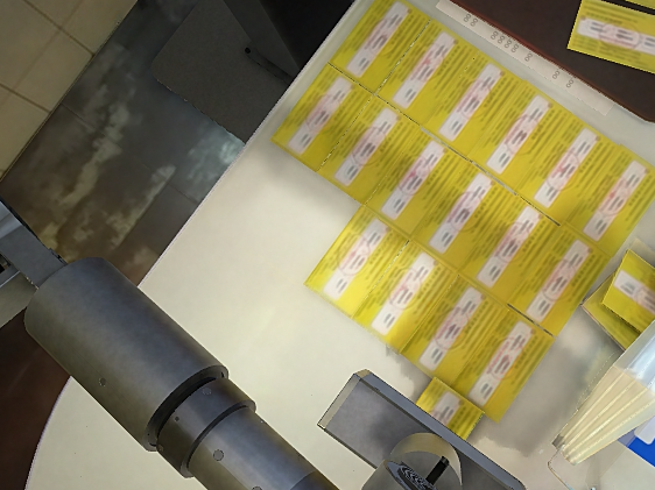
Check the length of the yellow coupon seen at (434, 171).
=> about 9.2 cm
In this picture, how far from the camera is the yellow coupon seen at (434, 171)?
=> about 75.4 cm
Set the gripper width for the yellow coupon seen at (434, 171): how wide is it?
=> about 5.5 cm
